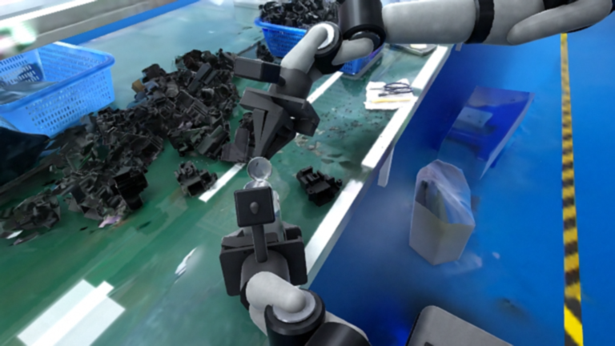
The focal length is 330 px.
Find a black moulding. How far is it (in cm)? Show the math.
Position in the image: (213, 146)
Opposite edges: (205, 155), (226, 129)
Span in pixels = sqrt((226 - 205)^2 + (155 - 129)^2) = 33 px
Physical span: about 7.0 cm
Distance = focal length * physical span / span in pixels = 330 * 7.0 / 33 = 70.0 cm
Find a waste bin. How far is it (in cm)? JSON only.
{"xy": [432, 212], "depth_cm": 114.3}
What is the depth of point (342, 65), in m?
0.486
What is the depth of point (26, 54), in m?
0.942
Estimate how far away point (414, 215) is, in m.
1.254
